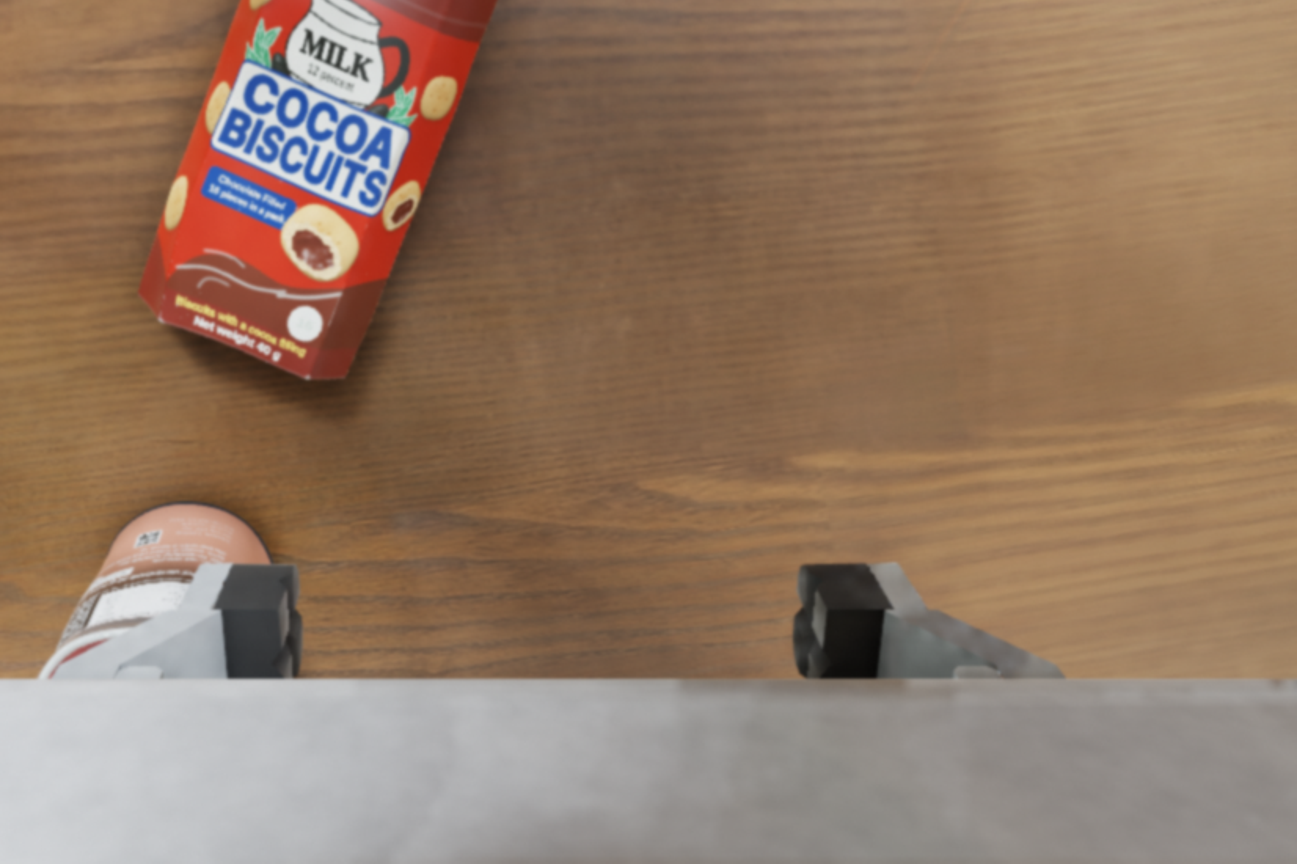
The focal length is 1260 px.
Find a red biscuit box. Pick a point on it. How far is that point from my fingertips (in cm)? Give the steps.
Where the fingertips would meet: at (547, 599), depth ≈ 20.0 cm
Red biscuit box: at (291, 146), depth ≈ 40.1 cm
Ahead = object depth - fingertip depth = 40.1 - 20.0 = 20.1 cm
Right of the fingertips ≈ -7.5 cm
Down from the fingertips ≈ -11.4 cm
Distance = √(ahead² + right² + down²) = √(20.1² + (-7.5)² + (-11.4)²) = 24.3 cm
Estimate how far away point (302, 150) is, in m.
0.401
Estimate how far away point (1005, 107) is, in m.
0.459
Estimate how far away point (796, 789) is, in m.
0.127
